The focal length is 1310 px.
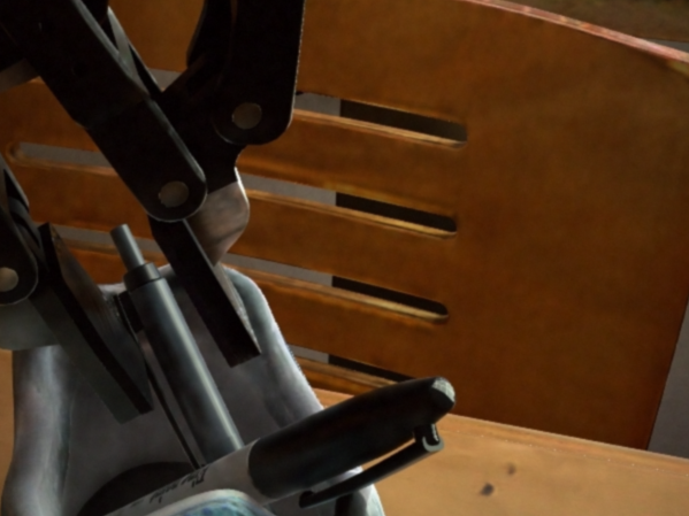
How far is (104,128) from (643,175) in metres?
0.305

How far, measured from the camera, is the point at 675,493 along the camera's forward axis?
0.380 meters

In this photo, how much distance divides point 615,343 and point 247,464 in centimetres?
29.4

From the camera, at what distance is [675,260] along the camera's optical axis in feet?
1.601

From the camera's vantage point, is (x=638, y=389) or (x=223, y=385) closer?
(x=223, y=385)

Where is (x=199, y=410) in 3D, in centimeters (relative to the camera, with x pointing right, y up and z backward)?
(-3.0, -3.2, -27.4)

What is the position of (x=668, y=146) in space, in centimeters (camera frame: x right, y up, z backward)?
(11.7, 4.0, -47.4)

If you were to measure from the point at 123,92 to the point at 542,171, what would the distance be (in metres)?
0.313

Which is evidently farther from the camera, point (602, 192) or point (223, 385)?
point (602, 192)

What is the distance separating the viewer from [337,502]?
23.3 cm

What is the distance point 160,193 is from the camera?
229 mm

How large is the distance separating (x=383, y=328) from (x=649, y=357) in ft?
0.378

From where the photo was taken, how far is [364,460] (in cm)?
22.7

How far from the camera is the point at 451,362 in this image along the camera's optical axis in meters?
0.553

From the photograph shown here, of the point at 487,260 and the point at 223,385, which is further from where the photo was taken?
the point at 487,260

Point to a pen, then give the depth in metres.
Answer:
[150,290], 0.277 metres

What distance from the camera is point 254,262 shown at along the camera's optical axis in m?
1.651

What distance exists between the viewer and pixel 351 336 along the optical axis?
0.570m
